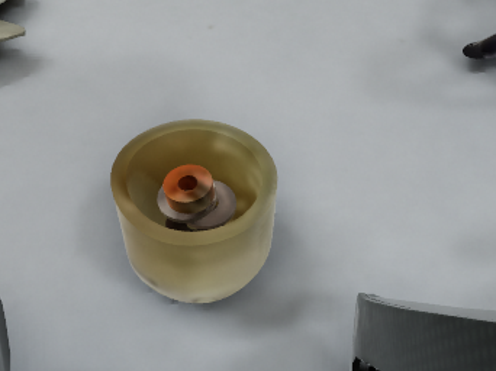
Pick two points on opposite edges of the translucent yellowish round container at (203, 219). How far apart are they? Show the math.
Real span ≈ 3.5 cm
Edges: (180, 120), (222, 298)
Span in pixels = √((222 - 180)² + (298 - 120)²) = 183 px
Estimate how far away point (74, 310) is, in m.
0.11
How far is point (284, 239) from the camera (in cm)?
12.3
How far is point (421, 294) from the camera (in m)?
0.12
